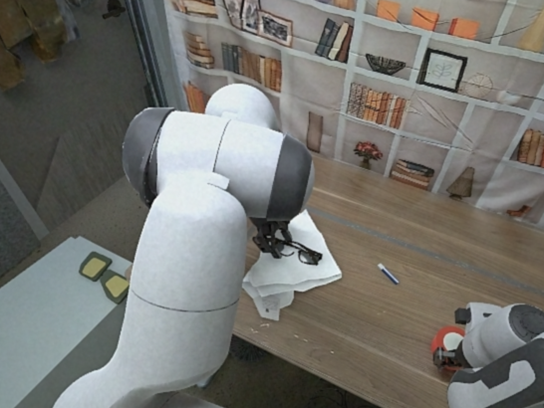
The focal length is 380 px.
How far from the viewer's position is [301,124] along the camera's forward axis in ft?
4.38

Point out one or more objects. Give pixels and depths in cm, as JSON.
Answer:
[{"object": "black glasses", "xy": [317, 256], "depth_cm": 104.1}, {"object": "white cloth", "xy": [278, 276], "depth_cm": 99.7}]

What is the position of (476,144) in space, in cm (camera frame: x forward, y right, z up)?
(107.2, 61.0, 17.6)

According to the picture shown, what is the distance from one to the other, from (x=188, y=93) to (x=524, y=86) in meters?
1.10

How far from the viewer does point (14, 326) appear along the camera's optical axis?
1557mm

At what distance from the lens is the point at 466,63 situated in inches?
37.78

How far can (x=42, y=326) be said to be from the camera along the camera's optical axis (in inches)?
61.09

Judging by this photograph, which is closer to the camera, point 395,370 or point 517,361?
point 517,361

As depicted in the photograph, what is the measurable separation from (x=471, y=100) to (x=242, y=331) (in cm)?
86.6

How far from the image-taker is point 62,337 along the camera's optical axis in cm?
151.5

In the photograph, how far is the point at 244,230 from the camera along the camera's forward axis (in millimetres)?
382

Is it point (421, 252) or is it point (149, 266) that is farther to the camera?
point (421, 252)

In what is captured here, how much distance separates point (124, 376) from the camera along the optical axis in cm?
37.8

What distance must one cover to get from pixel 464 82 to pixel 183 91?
98.3 cm

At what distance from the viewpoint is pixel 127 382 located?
37.5cm

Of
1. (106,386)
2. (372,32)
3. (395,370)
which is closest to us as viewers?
(106,386)

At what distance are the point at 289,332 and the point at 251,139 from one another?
2.013ft

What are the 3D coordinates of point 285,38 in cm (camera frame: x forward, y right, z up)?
(115.0, 4.6, 48.9)
